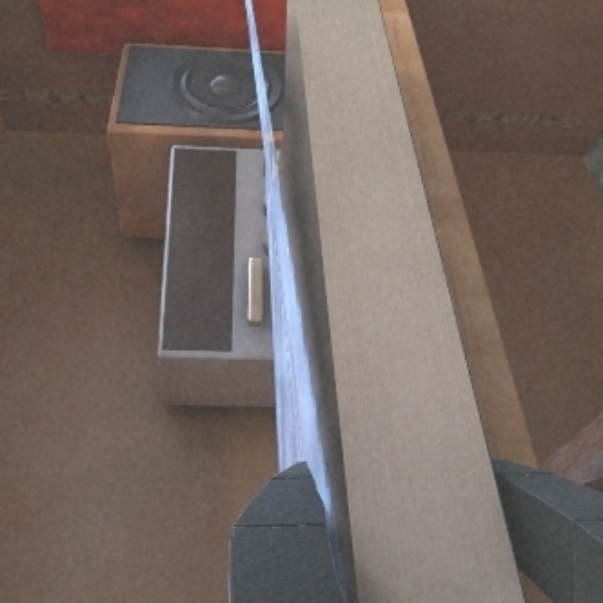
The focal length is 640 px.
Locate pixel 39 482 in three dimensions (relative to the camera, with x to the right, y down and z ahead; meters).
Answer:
(-0.186, 0.127, 0.451)

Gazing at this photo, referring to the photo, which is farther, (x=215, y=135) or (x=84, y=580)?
(x=215, y=135)

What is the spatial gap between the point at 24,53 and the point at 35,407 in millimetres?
329

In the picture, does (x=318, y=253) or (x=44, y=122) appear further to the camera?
(x=44, y=122)

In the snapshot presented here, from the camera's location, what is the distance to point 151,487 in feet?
1.511

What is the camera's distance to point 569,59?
2.020 ft

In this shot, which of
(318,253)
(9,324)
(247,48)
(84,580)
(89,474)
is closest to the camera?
(318,253)

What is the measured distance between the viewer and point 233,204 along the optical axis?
1.527ft

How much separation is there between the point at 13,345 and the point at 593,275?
1.722 ft

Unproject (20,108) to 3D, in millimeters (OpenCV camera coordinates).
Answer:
(-284, -196, 619)

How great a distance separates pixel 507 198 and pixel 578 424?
24.5 centimetres

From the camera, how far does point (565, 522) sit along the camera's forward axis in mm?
116

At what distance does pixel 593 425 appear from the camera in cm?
37.0

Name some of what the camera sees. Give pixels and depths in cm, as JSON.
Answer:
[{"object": "book", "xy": [415, 489], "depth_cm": 12.4}]

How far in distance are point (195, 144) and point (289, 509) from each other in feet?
1.355

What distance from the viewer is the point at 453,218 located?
0.727ft

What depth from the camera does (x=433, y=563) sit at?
118 millimetres

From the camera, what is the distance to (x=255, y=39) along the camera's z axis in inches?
7.11
